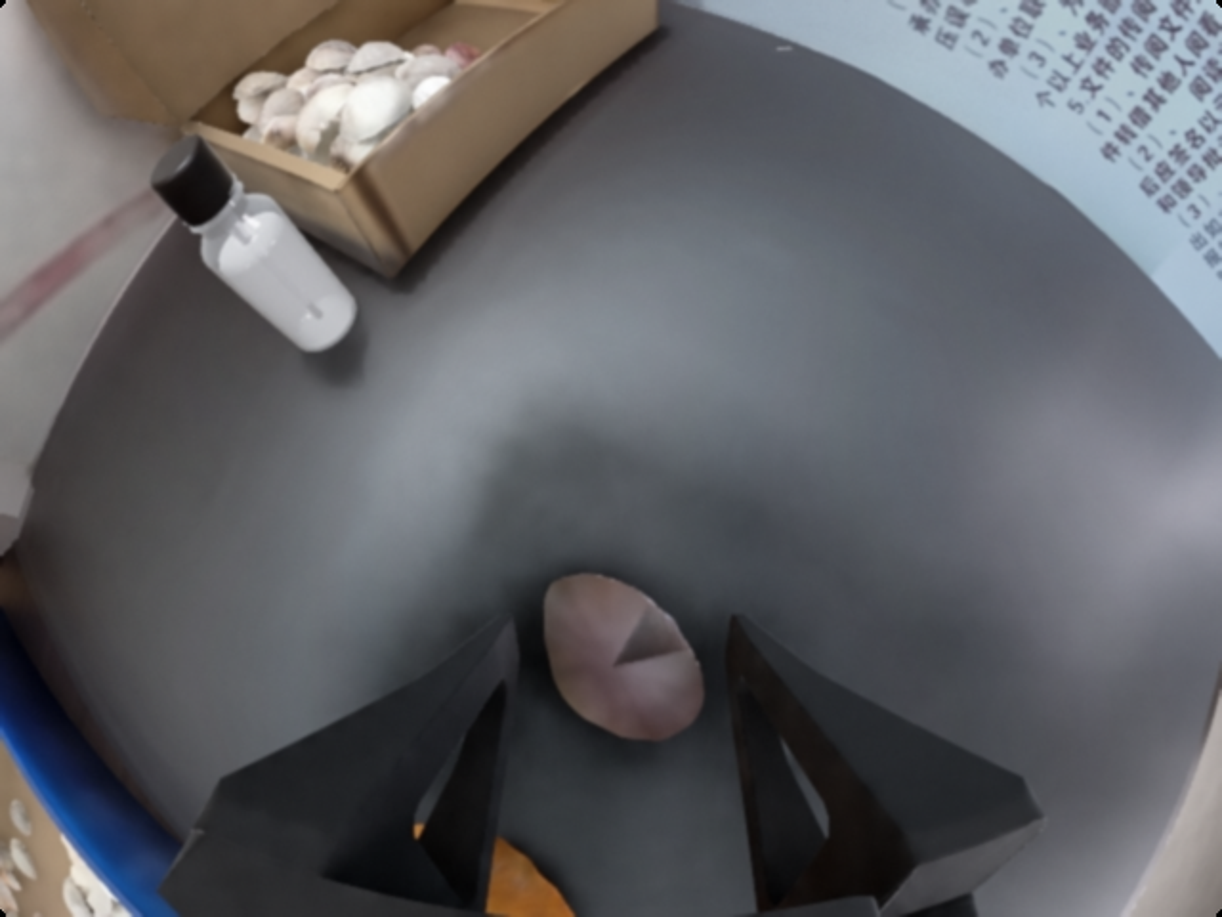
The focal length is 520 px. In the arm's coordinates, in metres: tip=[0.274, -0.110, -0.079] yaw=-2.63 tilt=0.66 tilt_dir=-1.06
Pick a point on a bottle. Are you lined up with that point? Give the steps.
Bottle: pixel (277, 274)
Where the gripper would land if it went straight down: (622, 634)
Error right in the picture ≈ -0.086 m
Error up in the picture ≈ 0.083 m
Picture right, in the arm's axes = (cos(yaw), sin(yaw)) = (cos(-2.63), sin(-2.63)) = (-0.872, -0.490)
Picture up, in the arm's axes = (-sin(yaw), cos(yaw)) = (0.490, -0.872)
Move = error right * picture right + error up * picture up = -0.086 * (-0.872, -0.490) + 0.083 * (0.490, -0.872) = (0.116, -0.030) m
Target = tip + move = (0.274, -0.110) + (0.116, -0.030) = (0.390, -0.140) m
Length of the move = sqrt(0.116^2 + (-0.030)^2) = 0.120 m
Lined up (within 0.02 m)? 0.120 >= 0.02, so no
